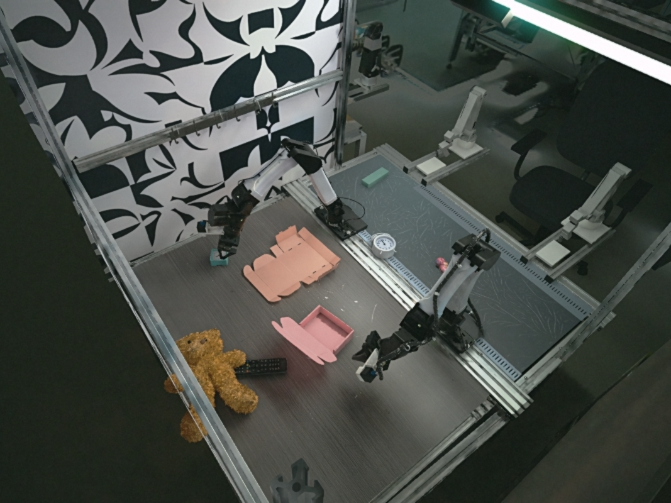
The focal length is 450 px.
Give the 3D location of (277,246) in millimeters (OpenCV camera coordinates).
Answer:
(-223, -21, 1708)

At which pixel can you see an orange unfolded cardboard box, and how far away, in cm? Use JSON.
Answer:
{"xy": [309, 261], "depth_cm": 168.0}

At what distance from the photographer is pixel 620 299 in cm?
119.2

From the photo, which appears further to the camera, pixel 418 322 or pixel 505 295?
pixel 505 295

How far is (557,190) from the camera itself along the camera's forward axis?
2.482 metres

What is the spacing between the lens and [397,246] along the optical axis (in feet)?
5.753

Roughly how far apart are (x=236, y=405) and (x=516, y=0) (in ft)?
4.107

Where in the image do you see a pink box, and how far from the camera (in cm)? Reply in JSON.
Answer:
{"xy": [327, 339], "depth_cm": 146.4}

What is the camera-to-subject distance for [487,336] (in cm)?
150.1

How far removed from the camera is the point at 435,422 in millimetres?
1301

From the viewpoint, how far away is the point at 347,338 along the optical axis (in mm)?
1431

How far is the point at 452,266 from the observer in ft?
3.830

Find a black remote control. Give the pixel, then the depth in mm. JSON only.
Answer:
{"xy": [248, 368], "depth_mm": 1360}

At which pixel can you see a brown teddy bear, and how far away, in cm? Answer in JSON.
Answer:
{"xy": [202, 363], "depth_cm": 131.4}

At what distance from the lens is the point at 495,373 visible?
141.5cm

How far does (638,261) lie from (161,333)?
3.789 feet

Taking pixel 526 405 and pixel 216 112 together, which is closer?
pixel 526 405

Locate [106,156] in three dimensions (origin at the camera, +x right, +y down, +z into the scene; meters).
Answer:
(-0.682, -0.282, 1.336)

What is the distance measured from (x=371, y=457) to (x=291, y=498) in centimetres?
98.4

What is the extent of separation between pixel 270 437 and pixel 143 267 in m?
0.786
